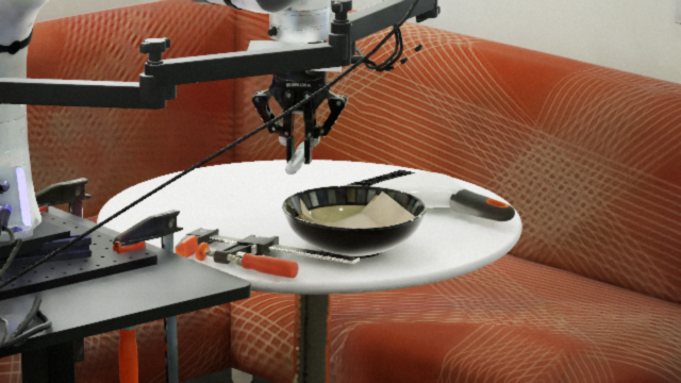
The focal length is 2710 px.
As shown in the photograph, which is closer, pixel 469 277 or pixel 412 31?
pixel 469 277

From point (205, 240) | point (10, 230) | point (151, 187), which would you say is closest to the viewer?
point (10, 230)

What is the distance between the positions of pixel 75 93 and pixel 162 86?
95 mm

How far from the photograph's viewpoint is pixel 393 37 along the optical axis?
4806 mm

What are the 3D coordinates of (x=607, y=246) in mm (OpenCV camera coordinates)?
(441, 91, 4490)

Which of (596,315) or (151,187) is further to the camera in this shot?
(596,315)

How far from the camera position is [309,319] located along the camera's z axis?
391.7cm

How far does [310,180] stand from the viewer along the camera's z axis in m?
4.076

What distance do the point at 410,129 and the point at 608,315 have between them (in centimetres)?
62.3

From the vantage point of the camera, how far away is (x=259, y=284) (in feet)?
11.849

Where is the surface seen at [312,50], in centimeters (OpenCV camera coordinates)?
(-3.1, -15.6, 299.5)

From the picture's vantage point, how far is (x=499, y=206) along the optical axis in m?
3.845

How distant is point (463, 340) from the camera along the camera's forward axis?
4.190 meters

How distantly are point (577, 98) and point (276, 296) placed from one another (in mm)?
605

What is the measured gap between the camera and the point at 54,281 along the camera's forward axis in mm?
3305

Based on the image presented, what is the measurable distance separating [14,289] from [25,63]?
0.291m

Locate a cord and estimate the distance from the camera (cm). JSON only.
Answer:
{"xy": [18, 339], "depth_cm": 307.4}

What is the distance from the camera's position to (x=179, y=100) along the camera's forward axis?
4994 millimetres
